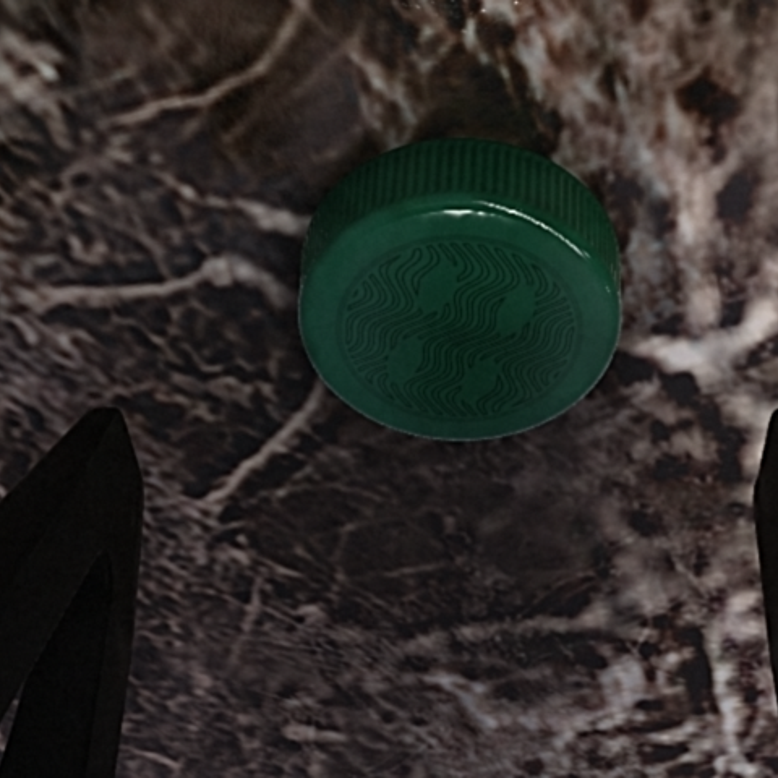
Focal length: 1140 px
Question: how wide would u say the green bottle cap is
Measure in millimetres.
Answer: 38 millimetres.

